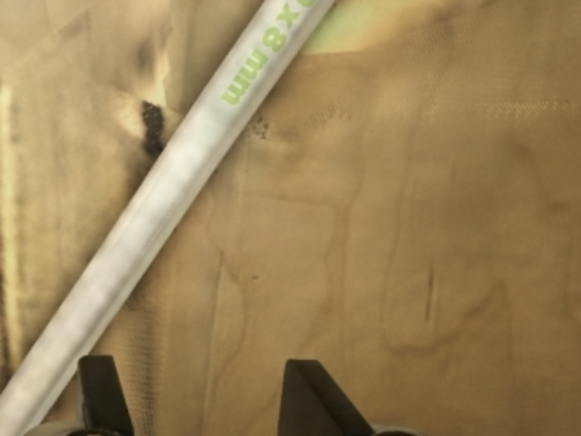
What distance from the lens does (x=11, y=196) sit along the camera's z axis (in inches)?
9.70

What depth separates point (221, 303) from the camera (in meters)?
0.276

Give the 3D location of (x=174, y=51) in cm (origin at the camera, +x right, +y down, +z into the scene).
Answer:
(-3.7, -5.2, 25.0)

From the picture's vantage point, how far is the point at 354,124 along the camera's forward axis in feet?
0.896

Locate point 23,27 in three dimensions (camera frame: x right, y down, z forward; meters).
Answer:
(-0.082, -0.059, 0.235)

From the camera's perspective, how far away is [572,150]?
297 mm

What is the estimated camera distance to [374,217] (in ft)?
0.929

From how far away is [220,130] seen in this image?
249mm

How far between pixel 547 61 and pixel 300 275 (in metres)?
0.103

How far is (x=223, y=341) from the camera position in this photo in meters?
0.280

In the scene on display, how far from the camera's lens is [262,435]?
11.55 inches

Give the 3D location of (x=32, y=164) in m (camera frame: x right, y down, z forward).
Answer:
(-0.083, -0.018, 0.246)

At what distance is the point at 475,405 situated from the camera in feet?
1.029

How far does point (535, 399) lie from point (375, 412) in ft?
0.198
